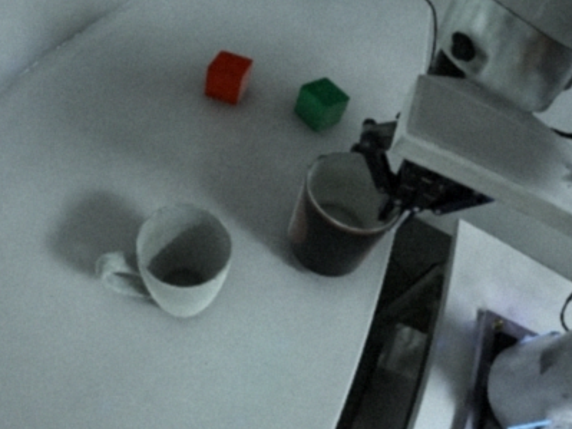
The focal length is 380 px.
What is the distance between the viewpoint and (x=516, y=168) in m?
0.15

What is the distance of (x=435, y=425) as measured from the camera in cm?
47.5

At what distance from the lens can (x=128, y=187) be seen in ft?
1.30

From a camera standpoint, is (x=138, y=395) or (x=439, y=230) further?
(x=439, y=230)

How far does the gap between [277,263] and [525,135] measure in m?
0.28

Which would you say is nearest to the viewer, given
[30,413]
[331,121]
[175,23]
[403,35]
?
[30,413]

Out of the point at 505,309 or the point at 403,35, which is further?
the point at 403,35

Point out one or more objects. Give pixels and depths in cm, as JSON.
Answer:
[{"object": "red cube", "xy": [231, 83], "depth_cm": 47.7}, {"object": "white mug", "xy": [182, 269], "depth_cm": 35.2}, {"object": "green cube", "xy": [331, 105], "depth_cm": 47.7}]

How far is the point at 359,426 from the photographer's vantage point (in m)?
0.99

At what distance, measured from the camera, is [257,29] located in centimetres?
63.7

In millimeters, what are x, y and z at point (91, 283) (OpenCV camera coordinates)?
(-185, 69, 329)

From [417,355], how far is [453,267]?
32.91 inches

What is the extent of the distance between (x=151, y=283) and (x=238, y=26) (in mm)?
542

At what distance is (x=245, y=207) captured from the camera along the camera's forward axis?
421 millimetres

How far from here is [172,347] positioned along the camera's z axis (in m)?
0.32

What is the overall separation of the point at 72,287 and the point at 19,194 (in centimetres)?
13.6

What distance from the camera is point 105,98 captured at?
46.1 centimetres

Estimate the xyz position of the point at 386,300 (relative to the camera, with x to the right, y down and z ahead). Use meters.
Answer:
(0.389, 0.334, 1.423)
